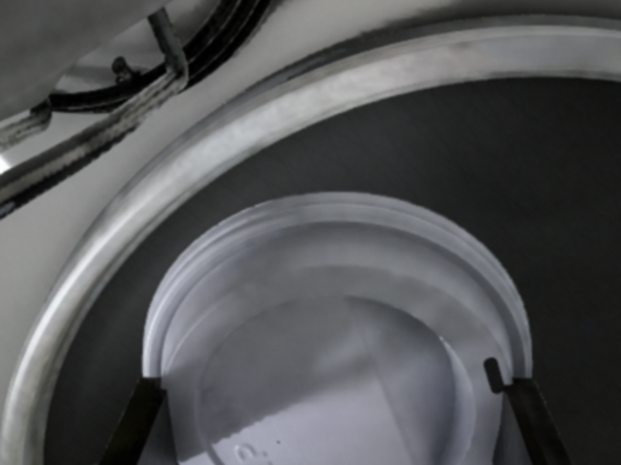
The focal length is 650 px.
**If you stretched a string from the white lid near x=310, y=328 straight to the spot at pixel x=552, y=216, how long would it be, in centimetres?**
15.4 centimetres

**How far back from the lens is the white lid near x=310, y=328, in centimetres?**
13.1 centimetres

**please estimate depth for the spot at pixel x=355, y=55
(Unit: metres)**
0.232 metres

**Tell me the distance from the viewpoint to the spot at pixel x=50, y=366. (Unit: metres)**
0.276 metres

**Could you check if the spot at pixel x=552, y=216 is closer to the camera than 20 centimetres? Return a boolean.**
false

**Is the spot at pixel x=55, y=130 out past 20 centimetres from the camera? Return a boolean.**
true

